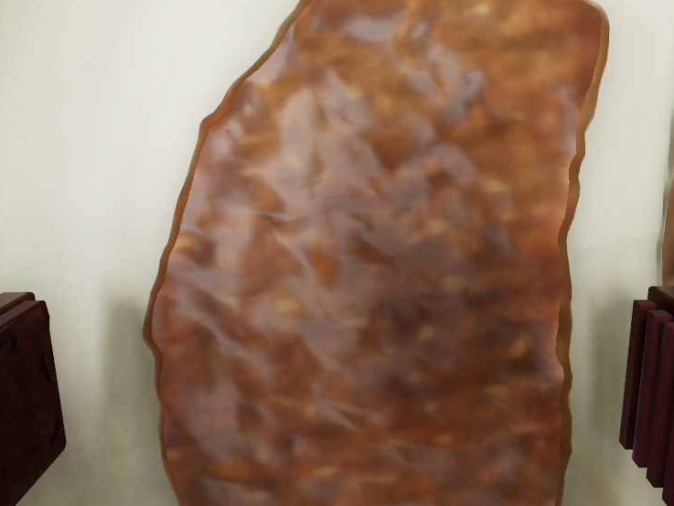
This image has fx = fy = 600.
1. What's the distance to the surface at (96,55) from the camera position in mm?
100
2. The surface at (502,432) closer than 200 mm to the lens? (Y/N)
Y
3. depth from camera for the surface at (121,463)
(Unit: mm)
102
